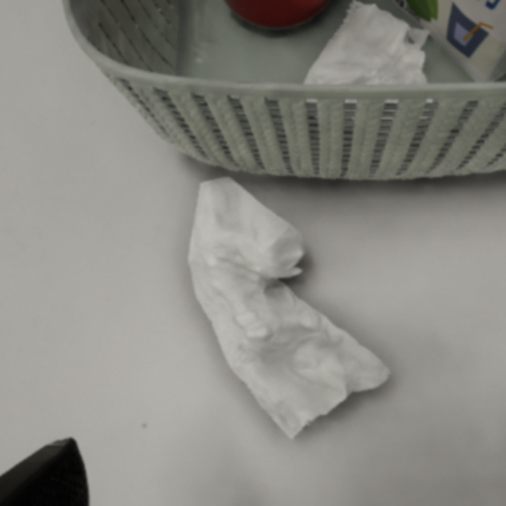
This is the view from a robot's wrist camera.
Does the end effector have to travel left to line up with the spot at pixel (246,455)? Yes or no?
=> yes
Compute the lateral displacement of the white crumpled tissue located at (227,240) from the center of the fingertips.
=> 3.7 cm to the left
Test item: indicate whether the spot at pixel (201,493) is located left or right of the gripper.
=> left
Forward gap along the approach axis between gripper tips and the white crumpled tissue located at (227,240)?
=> 11.0 cm
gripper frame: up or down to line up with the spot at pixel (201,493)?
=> down
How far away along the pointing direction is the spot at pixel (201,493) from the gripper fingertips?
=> 9.2 cm
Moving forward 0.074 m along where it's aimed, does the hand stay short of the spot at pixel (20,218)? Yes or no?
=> yes
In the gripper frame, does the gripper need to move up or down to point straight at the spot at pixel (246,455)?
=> down
